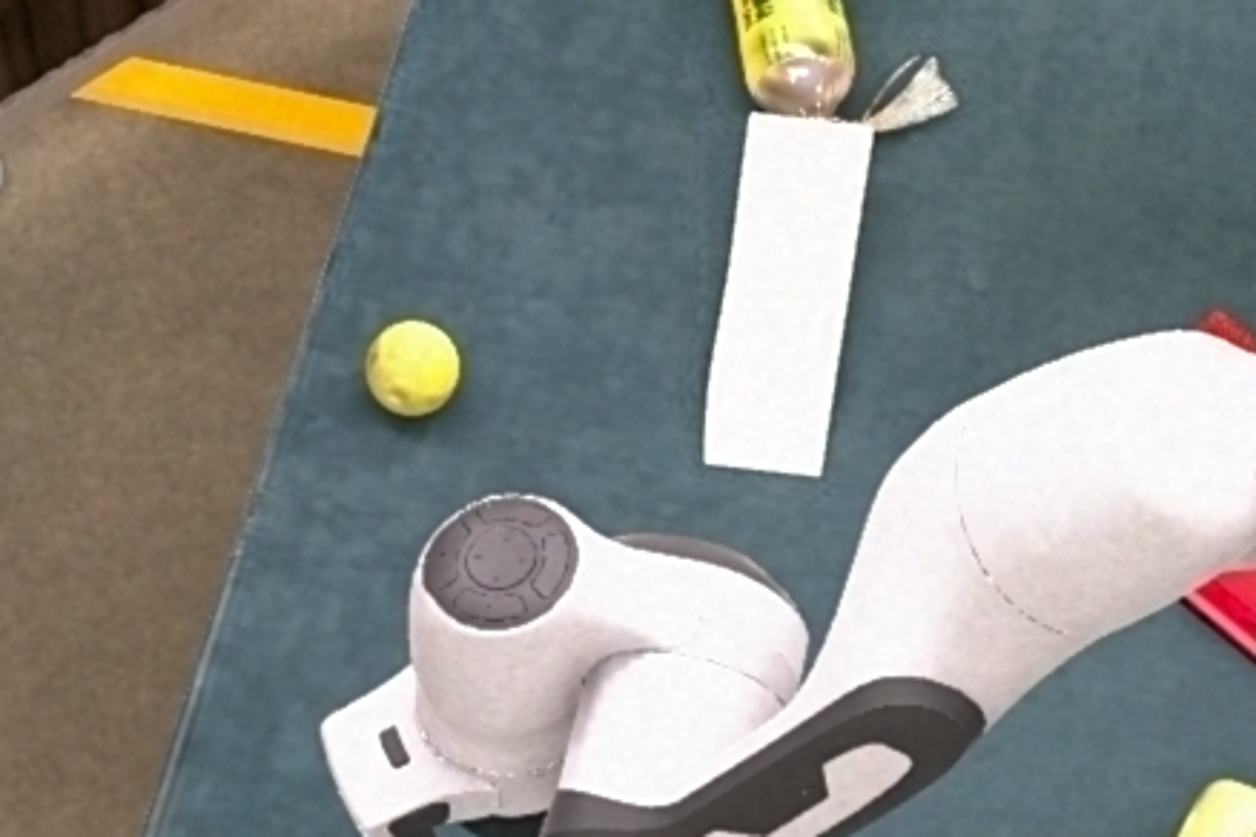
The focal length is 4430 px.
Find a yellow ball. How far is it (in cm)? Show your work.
Pixel: (428, 371)
Edge pixels: (378, 335), (444, 401)
Size in pixels = √((444 − 378)² + (401 − 335)²) = 93 px
Real size ≈ 5.1 cm
Distance = focal length × real size ÷ size in pixels = 4430 × 5.1 ÷ 93 = 242.9 cm
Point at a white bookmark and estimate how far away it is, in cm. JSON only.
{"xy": [758, 419], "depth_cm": 247.4}
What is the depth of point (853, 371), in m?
2.495
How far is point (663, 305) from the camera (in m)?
2.520
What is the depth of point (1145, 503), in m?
1.714
